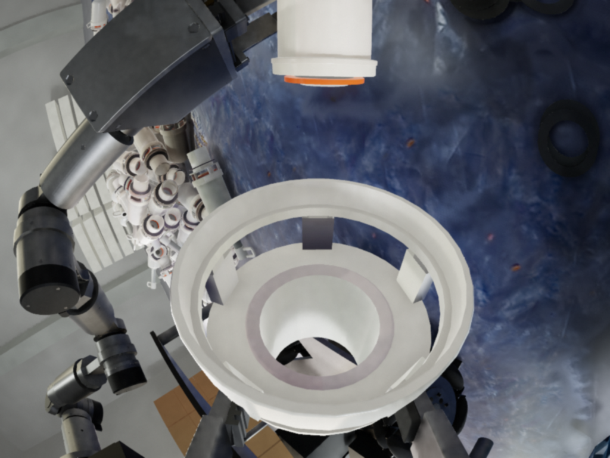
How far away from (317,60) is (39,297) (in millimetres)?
255

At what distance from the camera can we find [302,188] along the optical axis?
0.105 m

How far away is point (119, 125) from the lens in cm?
12.1

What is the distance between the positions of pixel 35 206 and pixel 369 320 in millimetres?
263

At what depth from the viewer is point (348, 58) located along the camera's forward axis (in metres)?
0.162

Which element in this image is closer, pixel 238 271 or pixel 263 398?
pixel 263 398

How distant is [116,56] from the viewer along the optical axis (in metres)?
0.093

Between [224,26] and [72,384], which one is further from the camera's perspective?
[72,384]

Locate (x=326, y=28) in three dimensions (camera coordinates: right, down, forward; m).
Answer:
(0.014, -0.130, 0.152)

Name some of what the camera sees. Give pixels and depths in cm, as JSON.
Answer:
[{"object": "white cylindrical housing", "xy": [166, 190], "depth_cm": 79.7}, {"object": "rubber ring", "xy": [545, 130], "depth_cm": 18.5}, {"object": "white plastic fitting", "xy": [324, 281], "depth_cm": 11.3}]

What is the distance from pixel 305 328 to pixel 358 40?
0.185 m

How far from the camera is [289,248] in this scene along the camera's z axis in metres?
0.121

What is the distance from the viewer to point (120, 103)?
10.2 cm

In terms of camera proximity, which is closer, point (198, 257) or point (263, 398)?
point (263, 398)

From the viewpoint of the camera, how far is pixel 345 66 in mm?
165

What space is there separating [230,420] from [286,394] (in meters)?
0.019

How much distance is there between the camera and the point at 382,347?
0.275ft

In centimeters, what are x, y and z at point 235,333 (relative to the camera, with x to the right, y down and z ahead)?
(-2.3, 3.5, 8.8)
